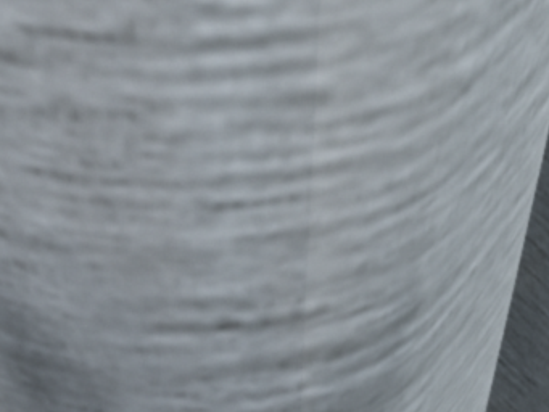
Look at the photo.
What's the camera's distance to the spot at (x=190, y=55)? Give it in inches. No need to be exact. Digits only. 4
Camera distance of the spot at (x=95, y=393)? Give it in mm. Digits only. 134
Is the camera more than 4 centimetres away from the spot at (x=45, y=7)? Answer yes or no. yes
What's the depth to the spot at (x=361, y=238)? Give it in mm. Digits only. 123
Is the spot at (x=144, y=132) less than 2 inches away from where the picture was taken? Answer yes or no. no
